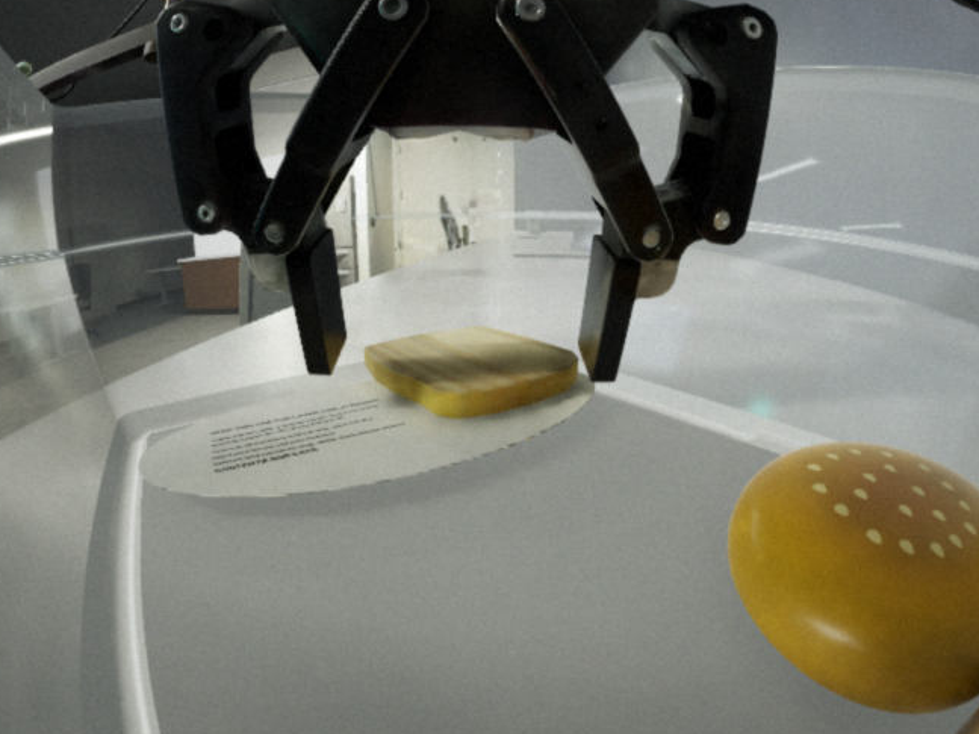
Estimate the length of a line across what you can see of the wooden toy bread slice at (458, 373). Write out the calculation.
True span ≈ 6.4 cm
Endpoints: (384, 386), (574, 354)
Span in the image = √((574 - 384)² + (386 - 354)²) = 193 px
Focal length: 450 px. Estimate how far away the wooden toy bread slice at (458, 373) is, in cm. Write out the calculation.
Depth = focal length × true span / span in the image = 450 × 6.4 / 193 = 14.9 cm
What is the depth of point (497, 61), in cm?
7.7
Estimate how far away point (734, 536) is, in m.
0.06
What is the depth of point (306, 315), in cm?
11.2
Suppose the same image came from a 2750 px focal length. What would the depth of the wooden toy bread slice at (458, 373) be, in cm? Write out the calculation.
Depth = focal length × true span / span in the image = 2750 × 6.4 / 193 = 91.2 cm
